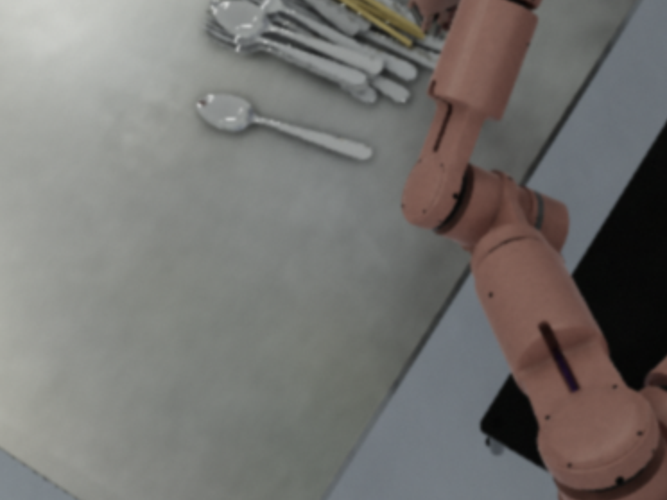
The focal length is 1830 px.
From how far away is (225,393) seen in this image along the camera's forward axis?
1855 mm

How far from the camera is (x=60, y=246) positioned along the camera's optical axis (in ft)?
6.29

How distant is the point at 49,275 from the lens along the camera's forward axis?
190.9cm

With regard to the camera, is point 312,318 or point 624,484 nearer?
point 624,484

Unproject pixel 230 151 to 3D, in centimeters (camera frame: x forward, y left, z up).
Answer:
(193.1, 10.9, 10.4)

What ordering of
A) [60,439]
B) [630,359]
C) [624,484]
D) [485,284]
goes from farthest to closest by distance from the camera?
[630,359] > [60,439] > [485,284] > [624,484]

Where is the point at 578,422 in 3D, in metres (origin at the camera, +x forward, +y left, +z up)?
(1.308, -0.173, -0.122)

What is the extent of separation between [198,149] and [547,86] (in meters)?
0.37

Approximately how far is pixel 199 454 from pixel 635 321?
28.41 inches

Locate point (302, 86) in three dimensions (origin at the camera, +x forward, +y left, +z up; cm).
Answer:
(194.6, 3.3, 17.3)

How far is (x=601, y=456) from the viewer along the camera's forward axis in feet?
4.20

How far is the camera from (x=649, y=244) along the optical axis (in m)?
2.36

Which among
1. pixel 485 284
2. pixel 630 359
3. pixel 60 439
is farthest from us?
pixel 630 359

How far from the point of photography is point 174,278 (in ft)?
6.22

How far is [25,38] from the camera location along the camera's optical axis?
1.99 metres

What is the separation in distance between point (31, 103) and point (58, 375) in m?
0.30

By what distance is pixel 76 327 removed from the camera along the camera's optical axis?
74.41 inches

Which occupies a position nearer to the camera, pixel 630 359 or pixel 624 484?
pixel 624 484

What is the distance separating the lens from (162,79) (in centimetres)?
196.2

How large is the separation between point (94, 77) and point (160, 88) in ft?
0.24

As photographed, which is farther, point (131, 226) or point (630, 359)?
point (630, 359)

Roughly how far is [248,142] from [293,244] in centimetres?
12.4

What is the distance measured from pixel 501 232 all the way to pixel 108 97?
631 mm
